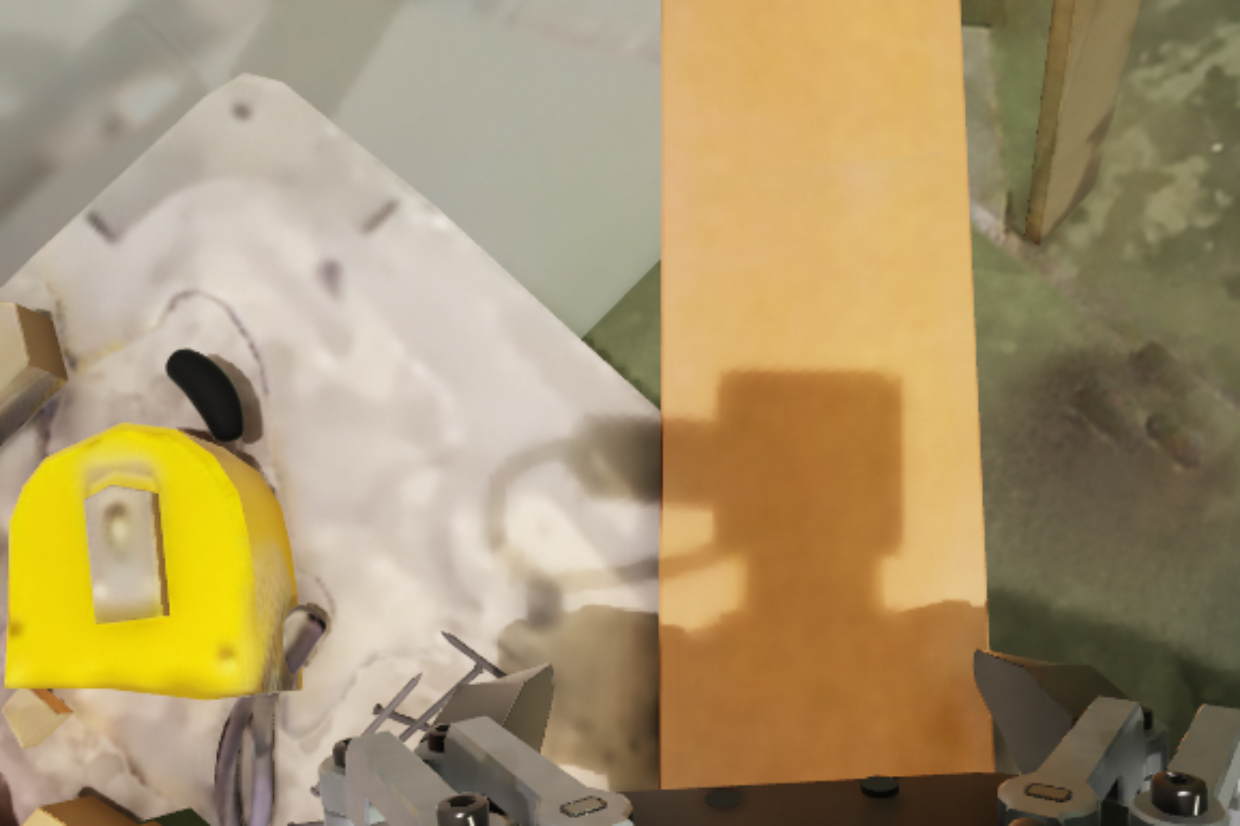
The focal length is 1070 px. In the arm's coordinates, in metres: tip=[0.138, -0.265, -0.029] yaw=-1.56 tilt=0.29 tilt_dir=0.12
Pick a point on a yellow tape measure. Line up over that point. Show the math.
Yellow tape measure: at (114, 580)
Going straight down, the gripper lands at: (758, 659)
Gap right in the image ≈ -0.158 m
Gap up in the image ≈ 0.025 m
Image right, in the arm's axes = (cos(yaw), sin(yaw)) = (cos(-1.56), sin(-1.56)) = (0.011, -1.000)
Image up, in the arm's axes = (-sin(yaw), cos(yaw)) = (1.000, 0.011)
Move = gap right · image right + gap up · image up = -0.158 · (0.011, -1.000) + 0.025 · (1.000, 0.011) = (0.023, 0.158) m
New position = tip + move = (0.138, -0.265) + (0.023, 0.158) = (0.161, -0.107) m
Distance to move = √(0.023² + 0.158²) = 0.160 m
Lined up before moving (within 0.02 m)? 0.160 ≥ 0.02, so no
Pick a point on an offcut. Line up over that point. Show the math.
Offcut: at (43, 717)
Going straight down, the gripper lands at: (758, 659)
Gap right in the image ≈ -0.191 m
Gap up in the image ≈ -0.010 m
Image right, in the arm's axes = (cos(yaw), sin(yaw)) = (cos(-1.56), sin(-1.56)) = (0.011, -1.000)
Image up, in the arm's axes = (-sin(yaw), cos(yaw)) = (1.000, 0.011)
Move = gap right · image right + gap up · image up = -0.191 · (0.011, -1.000) + (-0.010) · (1.000, 0.011) = (-0.012, 0.191) m
New position = tip + move = (0.138, -0.265) + (-0.012, 0.191) = (0.126, -0.074) m
Distance to move = √((-0.012)² + 0.191²) = 0.191 m
Lined up before moving (within 0.02 m)? 0.191 ≥ 0.02, so no
